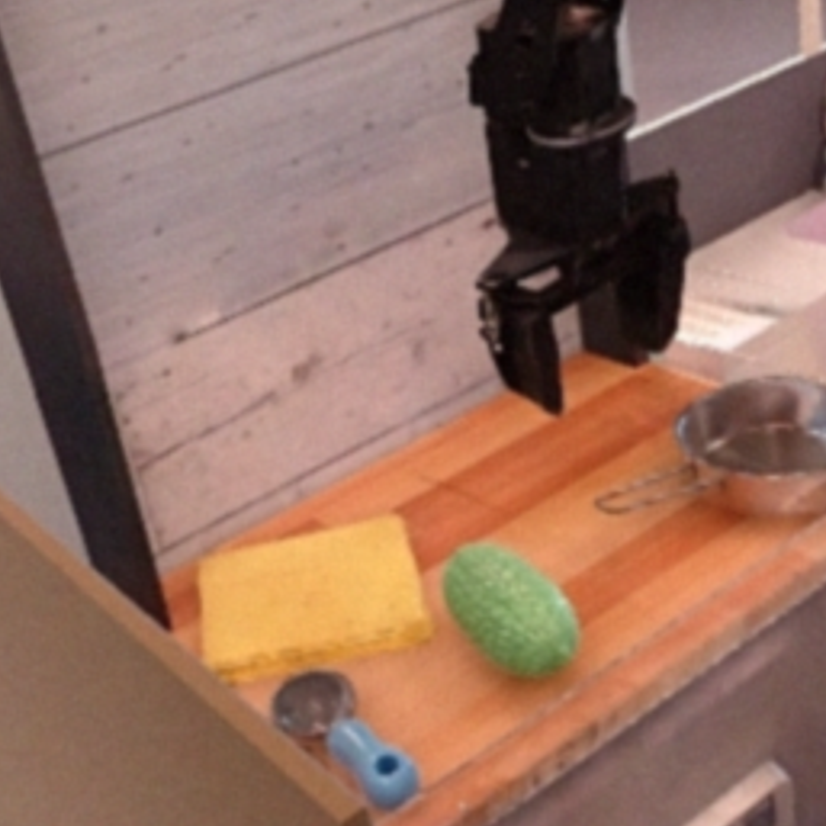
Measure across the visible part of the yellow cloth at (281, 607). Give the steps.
Actual size ≈ 10.5 cm
Edge pixels: (202, 625), (417, 577)
Size in the image = sqrt((417 - 202)^2 + (625 - 577)^2) = 220 px
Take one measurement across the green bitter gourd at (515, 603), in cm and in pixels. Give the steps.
Actual size ≈ 4.2 cm
Edge pixels: (474, 645), (544, 575)
Size in the image = sqrt((544 - 474)^2 + (645 - 575)^2) = 99 px
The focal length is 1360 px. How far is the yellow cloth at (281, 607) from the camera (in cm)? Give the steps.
Depth = focal length * actual size / size in the image = 1360 * 10.5 / 220 = 64.9 cm
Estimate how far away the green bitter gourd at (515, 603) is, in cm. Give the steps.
Depth = focal length * actual size / size in the image = 1360 * 4.2 / 99 = 57.7 cm
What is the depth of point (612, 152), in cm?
49.7
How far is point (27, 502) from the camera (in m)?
1.269
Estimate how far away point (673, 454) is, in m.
0.712
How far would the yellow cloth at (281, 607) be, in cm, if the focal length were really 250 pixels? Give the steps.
Depth = focal length * actual size / size in the image = 250 * 10.5 / 220 = 11.9 cm
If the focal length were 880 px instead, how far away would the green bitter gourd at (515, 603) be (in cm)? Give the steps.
Depth = focal length * actual size / size in the image = 880 * 4.2 / 99 = 37.3 cm
